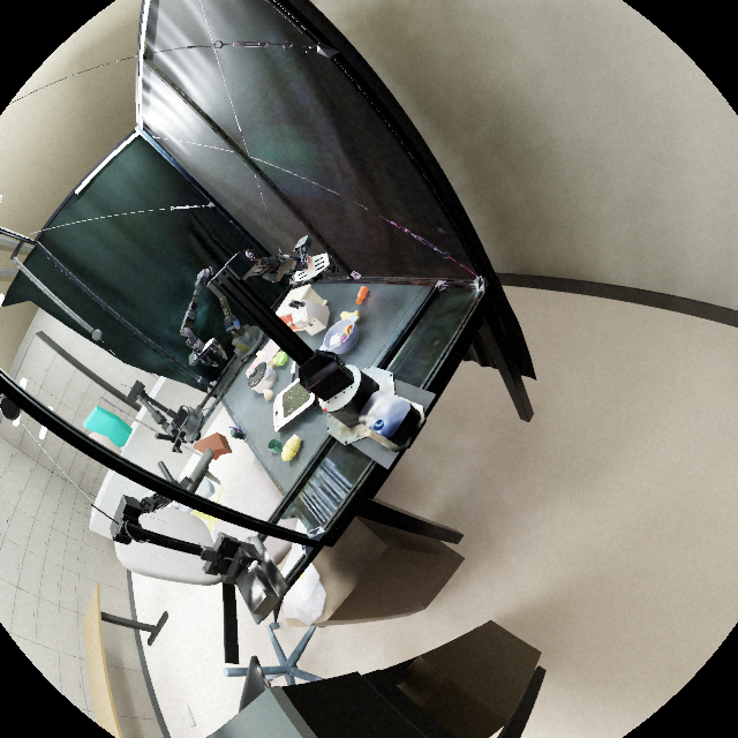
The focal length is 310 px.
What's the distance to the white toy stove at 286,415 from the camera position?
A. 900mm
B. 1508mm
C. 537mm
=> A. 900mm
What is the distance between the camera and the white knife block at 313,311?
A. 1083mm
B. 518mm
C. 2261mm
=> A. 1083mm
For this image, determine the depth of the blue bowl at 353,333.
A. 1822mm
B. 916mm
C. 460mm
D. 3625mm
=> B. 916mm
